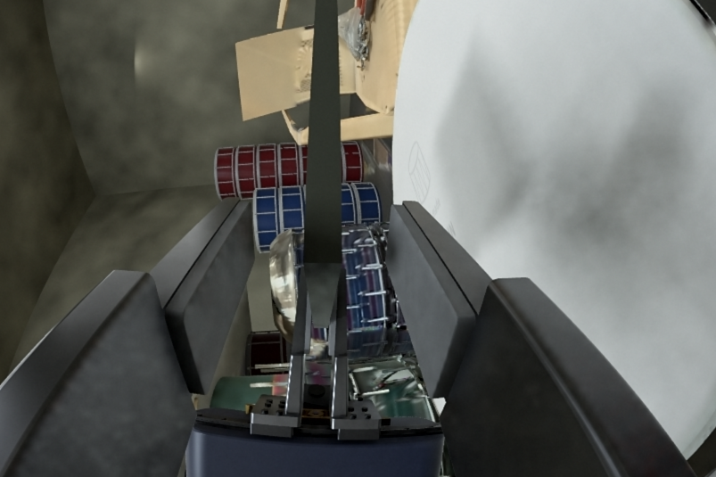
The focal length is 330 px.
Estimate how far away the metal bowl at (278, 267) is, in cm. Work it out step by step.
Actual size ≈ 35.0 cm
Edges: (279, 233), (286, 340)
Apparent size = √((286 − 279)² + (340 − 233)²) = 107 px
Depth = focal length × actual size / apparent size = 330 × 35.0 / 107 = 107.9 cm
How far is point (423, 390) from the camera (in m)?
0.620
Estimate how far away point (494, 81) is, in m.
0.212
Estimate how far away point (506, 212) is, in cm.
22.6
